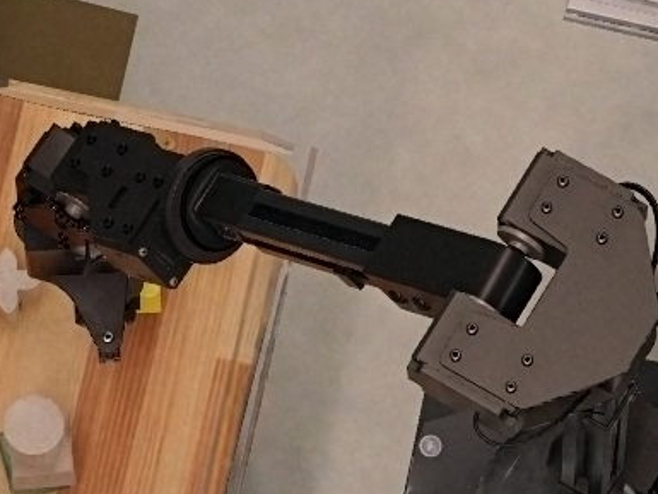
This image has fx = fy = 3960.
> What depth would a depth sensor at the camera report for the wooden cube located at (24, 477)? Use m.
About 1.83 m.
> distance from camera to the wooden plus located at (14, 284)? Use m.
About 1.89 m.
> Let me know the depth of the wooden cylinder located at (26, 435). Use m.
About 1.80 m.
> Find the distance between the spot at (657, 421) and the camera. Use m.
About 1.74 m.
